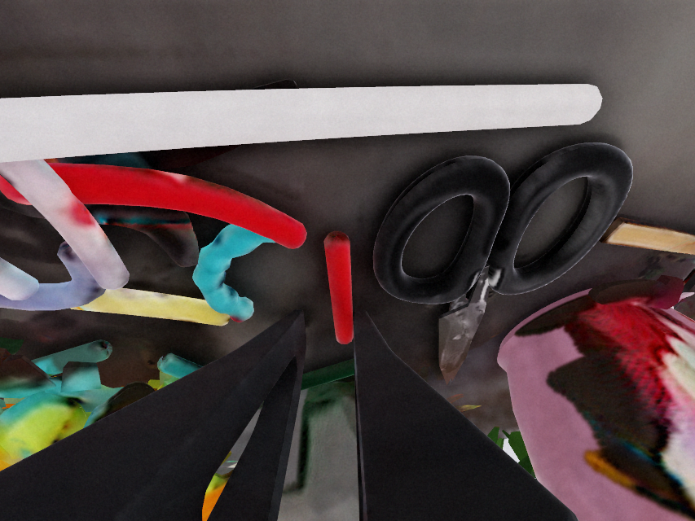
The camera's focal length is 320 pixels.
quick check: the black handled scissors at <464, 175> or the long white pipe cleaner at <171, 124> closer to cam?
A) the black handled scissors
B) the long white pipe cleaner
B

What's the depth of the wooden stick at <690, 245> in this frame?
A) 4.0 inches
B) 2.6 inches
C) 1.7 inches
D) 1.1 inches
A

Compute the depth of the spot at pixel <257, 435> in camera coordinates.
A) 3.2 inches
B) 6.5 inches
A

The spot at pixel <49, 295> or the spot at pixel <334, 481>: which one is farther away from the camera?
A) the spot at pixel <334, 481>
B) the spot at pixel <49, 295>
A

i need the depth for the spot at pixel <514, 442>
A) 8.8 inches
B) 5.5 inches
A

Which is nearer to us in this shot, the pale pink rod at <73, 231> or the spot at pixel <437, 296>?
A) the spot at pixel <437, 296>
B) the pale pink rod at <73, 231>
B

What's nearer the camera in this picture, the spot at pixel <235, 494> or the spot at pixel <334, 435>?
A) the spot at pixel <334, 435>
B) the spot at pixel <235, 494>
B

